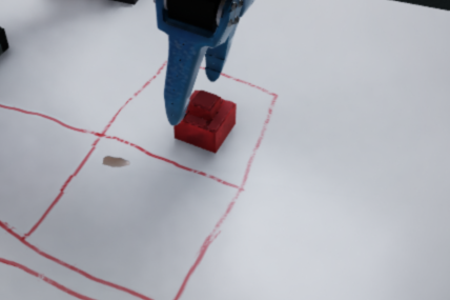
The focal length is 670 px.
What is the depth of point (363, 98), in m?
0.48
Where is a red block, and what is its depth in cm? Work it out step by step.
Pixel: (203, 127)
Edges: (196, 146), (216, 95)
Span in pixels = √((216 - 196)² + (146 - 95)²) = 55 px
Physical span ≈ 3.8 cm
Depth = focal length × physical span / span in pixels = 670 × 3.8 / 55 = 46.3 cm
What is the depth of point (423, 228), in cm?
39.8
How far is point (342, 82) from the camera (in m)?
0.50
